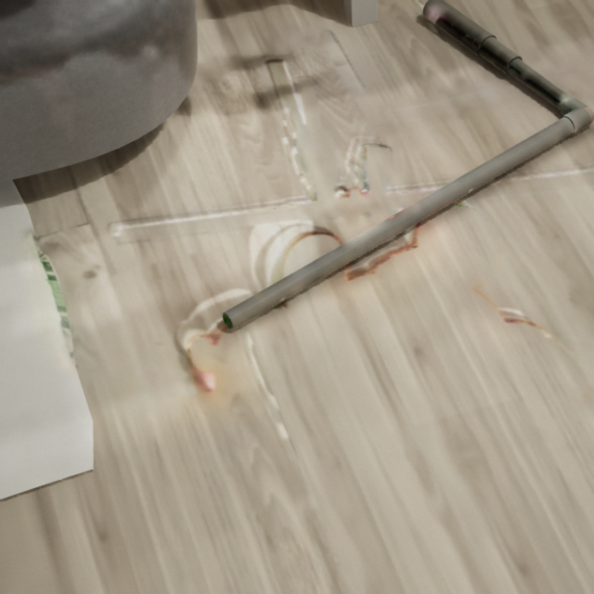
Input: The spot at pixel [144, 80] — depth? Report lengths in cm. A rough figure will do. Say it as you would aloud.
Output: Two hundred thirty-three centimetres
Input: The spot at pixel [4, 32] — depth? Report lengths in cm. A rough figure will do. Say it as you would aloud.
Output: Two hundred twenty-four centimetres
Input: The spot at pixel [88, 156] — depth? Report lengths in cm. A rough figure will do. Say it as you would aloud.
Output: Two hundred thirty-six centimetres
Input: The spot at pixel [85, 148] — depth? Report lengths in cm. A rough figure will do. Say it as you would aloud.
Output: Two hundred thirty-five centimetres
